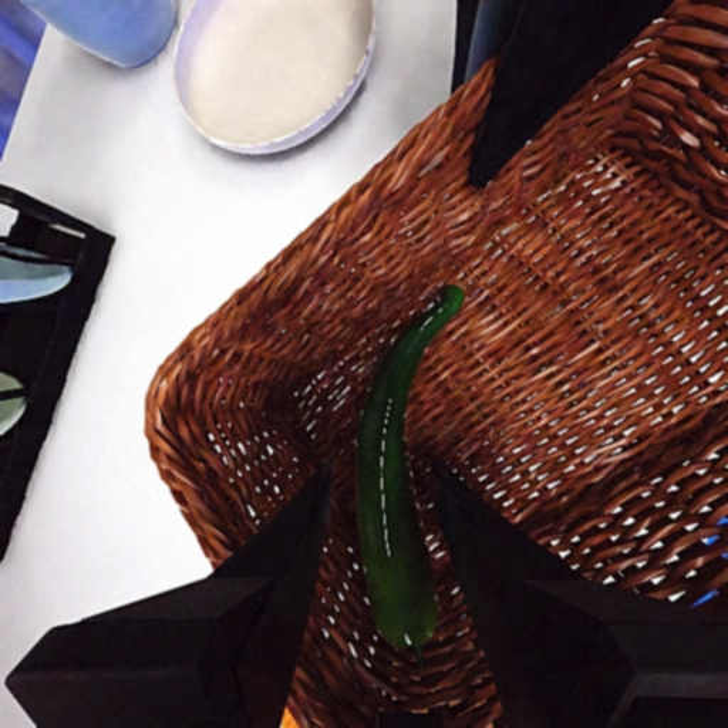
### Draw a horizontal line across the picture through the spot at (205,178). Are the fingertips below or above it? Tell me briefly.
In the picture, the fingertips are below the spot at (205,178).

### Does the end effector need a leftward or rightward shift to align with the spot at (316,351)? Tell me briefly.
To line up with the spot at (316,351), the gripper must shift left.

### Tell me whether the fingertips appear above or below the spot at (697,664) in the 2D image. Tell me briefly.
The fingertips appear above the spot at (697,664) in the 2D image.

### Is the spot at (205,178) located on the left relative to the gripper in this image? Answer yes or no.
Yes.

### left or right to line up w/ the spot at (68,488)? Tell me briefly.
For alignment with the spot at (68,488), the direction of travel is left.

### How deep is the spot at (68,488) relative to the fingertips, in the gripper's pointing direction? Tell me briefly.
The axial distance from the jaws to the spot at (68,488) is 129 mm.

